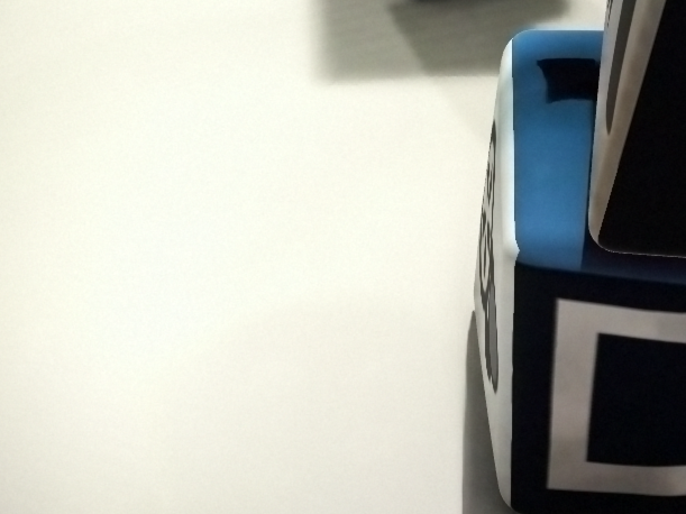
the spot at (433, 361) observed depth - 38.5 cm
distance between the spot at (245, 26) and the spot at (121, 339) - 14.8 cm
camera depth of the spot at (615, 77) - 27.3 cm
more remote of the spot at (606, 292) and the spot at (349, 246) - the spot at (349, 246)
